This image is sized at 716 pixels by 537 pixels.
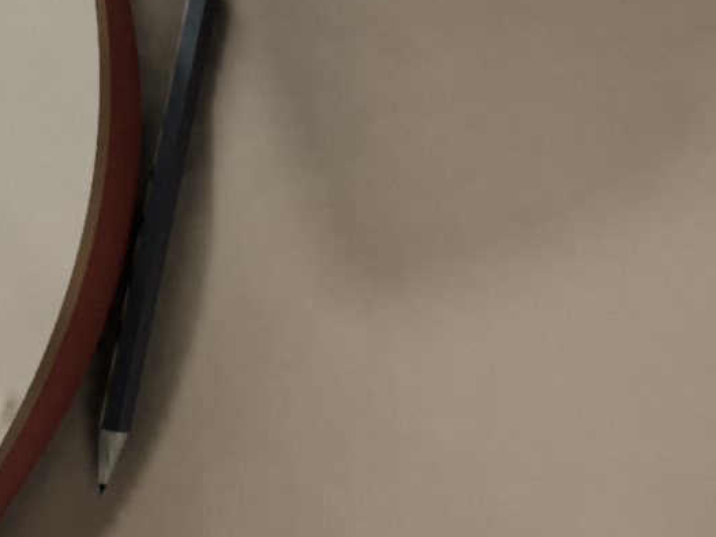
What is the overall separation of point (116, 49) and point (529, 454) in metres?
0.119

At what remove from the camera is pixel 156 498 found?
19.9 centimetres

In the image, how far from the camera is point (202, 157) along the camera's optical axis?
20.4 centimetres

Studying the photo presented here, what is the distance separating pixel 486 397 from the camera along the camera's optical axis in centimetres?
19.4

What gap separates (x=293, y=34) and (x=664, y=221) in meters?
0.088

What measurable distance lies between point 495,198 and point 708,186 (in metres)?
0.043

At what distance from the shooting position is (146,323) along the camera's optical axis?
197 mm

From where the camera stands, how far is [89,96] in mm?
178

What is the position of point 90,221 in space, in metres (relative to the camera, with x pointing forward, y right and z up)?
(0.178, -0.051, 0.009)

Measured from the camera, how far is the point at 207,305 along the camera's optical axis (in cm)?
20.1

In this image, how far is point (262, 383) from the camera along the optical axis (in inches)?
7.83

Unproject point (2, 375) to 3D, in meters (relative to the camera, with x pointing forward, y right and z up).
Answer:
(0.175, -0.067, -0.020)

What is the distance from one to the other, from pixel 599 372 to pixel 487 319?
0.082 ft

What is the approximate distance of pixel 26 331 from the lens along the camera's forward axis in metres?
0.175

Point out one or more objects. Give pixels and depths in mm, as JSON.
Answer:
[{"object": "black pencil", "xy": [179, 116], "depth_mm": 199}]
